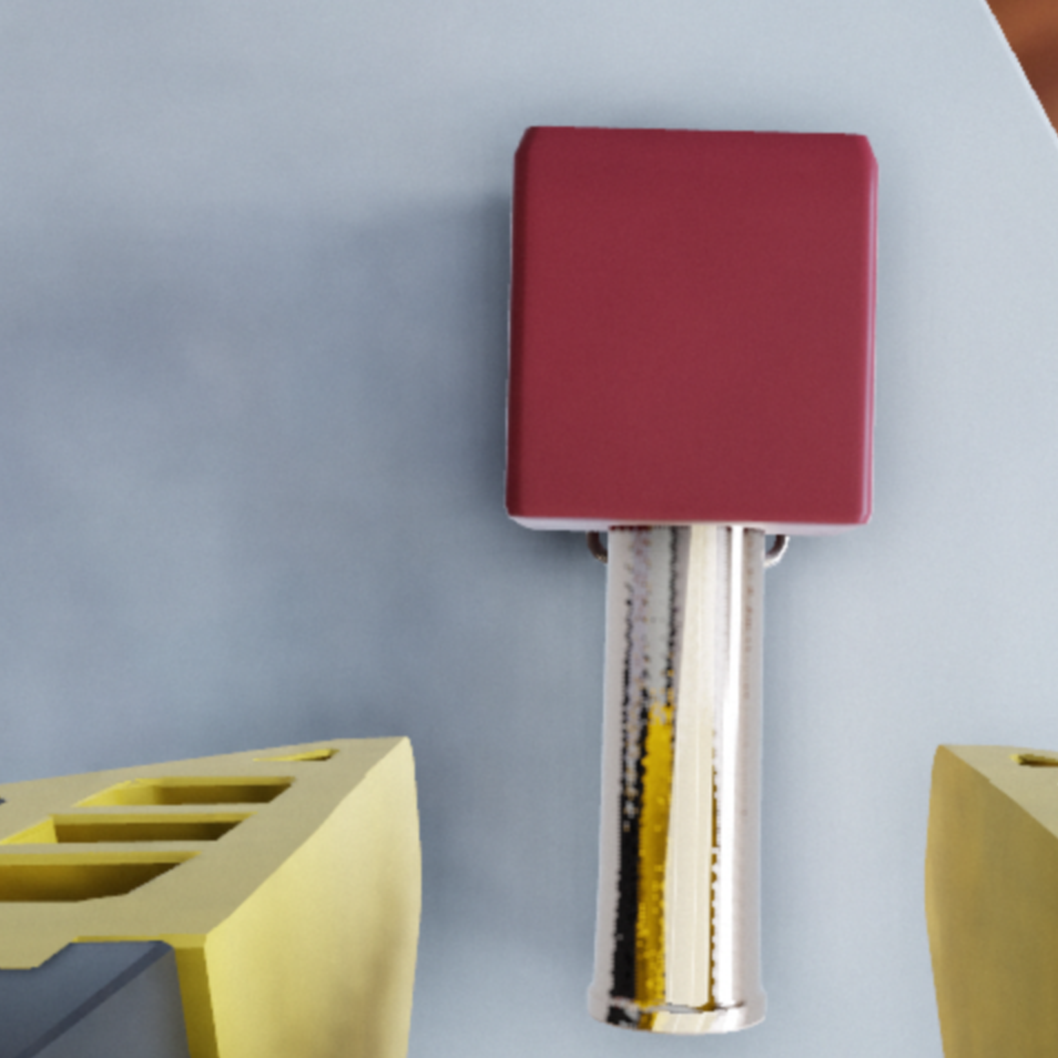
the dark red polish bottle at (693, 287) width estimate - 0.030 m
